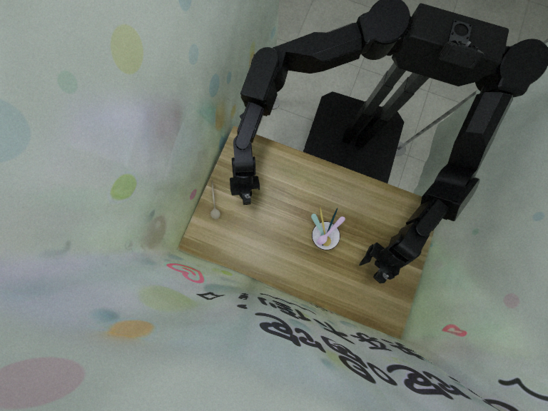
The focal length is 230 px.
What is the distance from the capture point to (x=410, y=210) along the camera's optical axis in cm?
98.4

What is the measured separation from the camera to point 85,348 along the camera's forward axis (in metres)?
0.257

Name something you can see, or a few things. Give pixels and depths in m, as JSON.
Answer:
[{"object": "white bowl", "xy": [335, 233], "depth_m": 0.941}]

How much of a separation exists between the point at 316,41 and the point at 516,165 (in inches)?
29.63

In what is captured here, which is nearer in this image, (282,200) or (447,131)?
(282,200)

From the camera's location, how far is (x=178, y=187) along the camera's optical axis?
2.438 feet

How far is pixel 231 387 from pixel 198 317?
0.185 meters

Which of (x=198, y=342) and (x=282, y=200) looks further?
(x=282, y=200)

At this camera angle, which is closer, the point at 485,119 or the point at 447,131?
the point at 485,119

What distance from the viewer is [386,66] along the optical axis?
191.3 cm

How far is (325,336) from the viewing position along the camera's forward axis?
530 millimetres

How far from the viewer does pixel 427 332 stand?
805 mm

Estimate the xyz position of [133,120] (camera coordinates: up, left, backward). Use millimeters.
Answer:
(175, 290, -465)

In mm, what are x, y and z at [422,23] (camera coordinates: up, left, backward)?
(512, -417, -634)

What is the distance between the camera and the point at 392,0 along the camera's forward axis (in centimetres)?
63.4

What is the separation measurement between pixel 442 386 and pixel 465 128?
72.6cm

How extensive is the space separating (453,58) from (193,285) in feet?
3.019

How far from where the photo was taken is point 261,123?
182.7 cm
